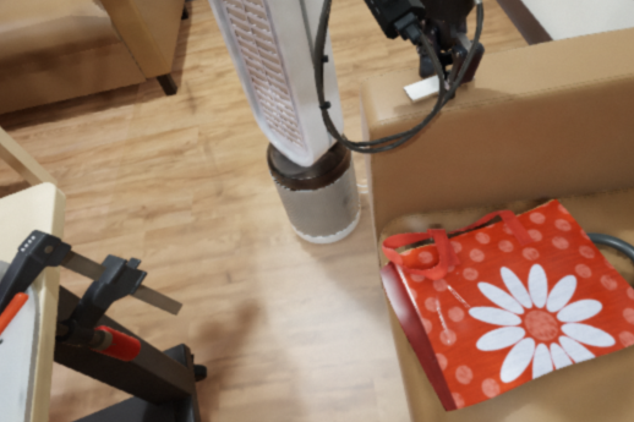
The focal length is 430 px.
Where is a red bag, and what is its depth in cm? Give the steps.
Pixel: (539, 284)
Opposite edges: (403, 331), (603, 256)
Apparent span = sqrt((603 - 403)^2 + (331 - 256)^2) = 214 px
Real span: about 29.1 cm
Depth = focal length * real span / apparent span = 430 * 29.1 / 214 = 58.5 cm
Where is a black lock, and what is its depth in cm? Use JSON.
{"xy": [628, 250], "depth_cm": 61.3}
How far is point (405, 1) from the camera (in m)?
0.396
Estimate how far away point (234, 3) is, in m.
0.755
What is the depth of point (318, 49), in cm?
34.6
